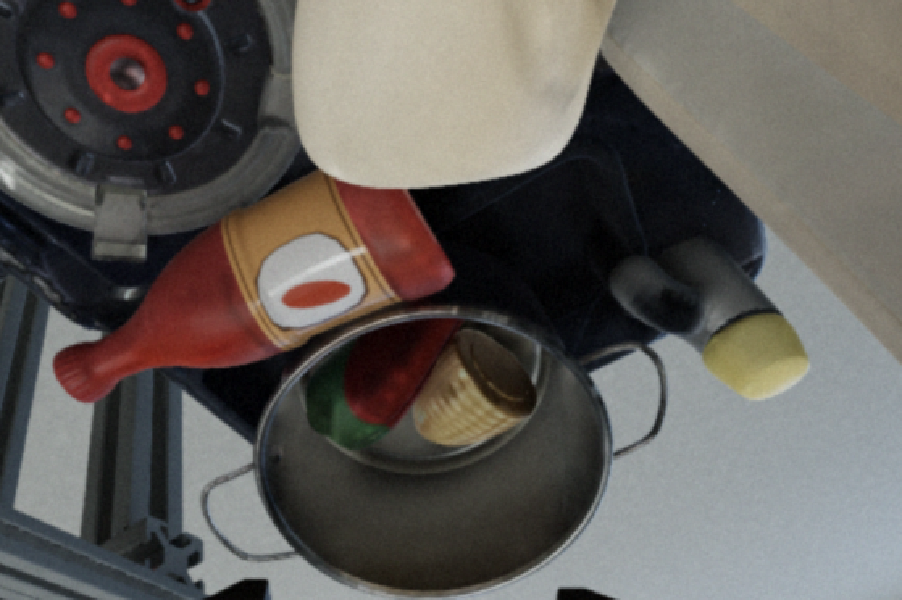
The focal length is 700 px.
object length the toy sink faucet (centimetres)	6
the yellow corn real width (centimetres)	3
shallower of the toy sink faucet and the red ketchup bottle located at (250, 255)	red ketchup bottle
